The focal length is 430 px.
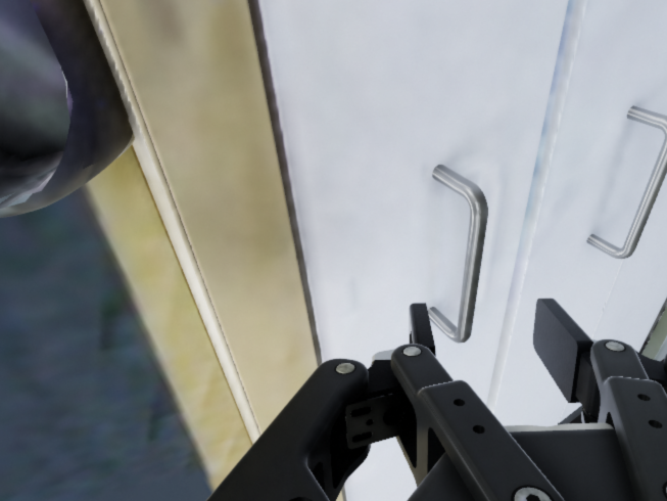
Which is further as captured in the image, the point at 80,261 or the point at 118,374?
the point at 118,374

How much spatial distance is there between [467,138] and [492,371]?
0.769ft

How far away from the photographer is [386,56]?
0.171 m

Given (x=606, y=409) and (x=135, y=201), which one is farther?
(x=135, y=201)

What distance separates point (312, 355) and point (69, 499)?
18.3 cm

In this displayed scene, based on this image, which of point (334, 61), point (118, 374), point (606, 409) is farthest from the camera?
point (118, 374)

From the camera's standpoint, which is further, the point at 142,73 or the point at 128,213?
the point at 128,213

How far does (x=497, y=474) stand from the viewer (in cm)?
6.9

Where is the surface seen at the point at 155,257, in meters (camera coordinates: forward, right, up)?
(0.250, -0.089, -0.004)

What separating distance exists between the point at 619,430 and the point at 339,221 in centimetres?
14.2

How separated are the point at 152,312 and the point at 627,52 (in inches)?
12.04

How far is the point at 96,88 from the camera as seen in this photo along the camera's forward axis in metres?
0.138

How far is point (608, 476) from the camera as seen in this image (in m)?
0.073

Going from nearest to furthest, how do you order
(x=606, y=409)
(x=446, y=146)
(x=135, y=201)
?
(x=606, y=409)
(x=446, y=146)
(x=135, y=201)

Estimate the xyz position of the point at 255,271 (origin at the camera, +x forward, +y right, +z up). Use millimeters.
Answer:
(190, -29, -9)

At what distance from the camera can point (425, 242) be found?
23.5 cm

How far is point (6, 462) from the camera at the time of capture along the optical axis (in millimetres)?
260

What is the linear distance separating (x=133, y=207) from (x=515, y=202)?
0.691ft

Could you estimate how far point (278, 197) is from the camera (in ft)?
0.582

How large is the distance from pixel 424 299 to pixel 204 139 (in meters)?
0.159

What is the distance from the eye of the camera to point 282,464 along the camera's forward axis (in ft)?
0.279

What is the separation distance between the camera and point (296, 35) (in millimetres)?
153

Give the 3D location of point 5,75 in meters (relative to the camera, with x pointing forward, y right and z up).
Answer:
(0.159, -0.099, 0.055)
